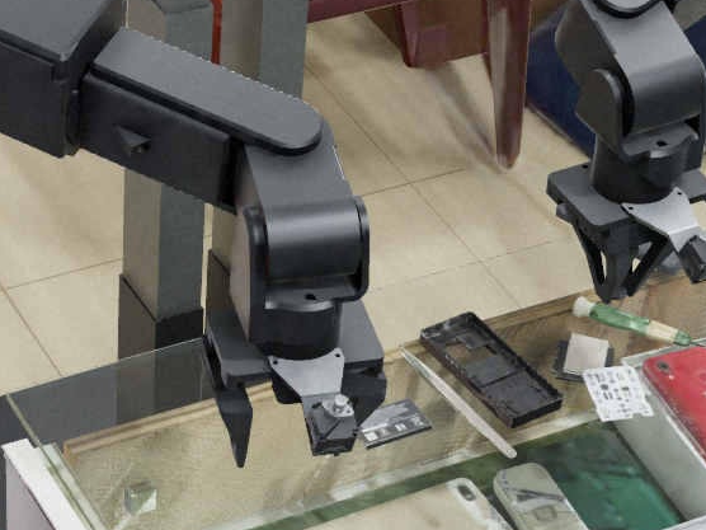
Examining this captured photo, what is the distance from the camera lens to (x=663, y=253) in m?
1.895

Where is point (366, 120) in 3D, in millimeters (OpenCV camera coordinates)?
(19, -205, 3848)

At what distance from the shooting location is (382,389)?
171.3 centimetres

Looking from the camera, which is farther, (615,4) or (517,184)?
(517,184)

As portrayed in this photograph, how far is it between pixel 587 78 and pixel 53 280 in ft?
5.851

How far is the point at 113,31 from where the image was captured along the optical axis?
1715 millimetres

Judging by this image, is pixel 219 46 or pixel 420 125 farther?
pixel 420 125

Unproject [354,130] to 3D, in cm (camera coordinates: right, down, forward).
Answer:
(0.3, -19.0, 382.6)

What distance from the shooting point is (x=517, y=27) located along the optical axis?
356.9 centimetres

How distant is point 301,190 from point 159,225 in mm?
815

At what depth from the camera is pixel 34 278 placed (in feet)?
11.519

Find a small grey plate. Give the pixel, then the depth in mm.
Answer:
(563, 367), 1962 mm

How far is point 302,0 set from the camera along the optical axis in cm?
237.8

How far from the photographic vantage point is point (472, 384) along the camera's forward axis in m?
1.931

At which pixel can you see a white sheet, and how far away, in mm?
(615, 395), 1940 mm

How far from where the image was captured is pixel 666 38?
181.5 cm

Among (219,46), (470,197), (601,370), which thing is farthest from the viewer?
(470,197)

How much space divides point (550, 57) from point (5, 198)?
816 mm

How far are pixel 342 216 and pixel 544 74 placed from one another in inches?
88.97

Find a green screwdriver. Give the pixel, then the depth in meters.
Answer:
(634, 324), 1.993 meters
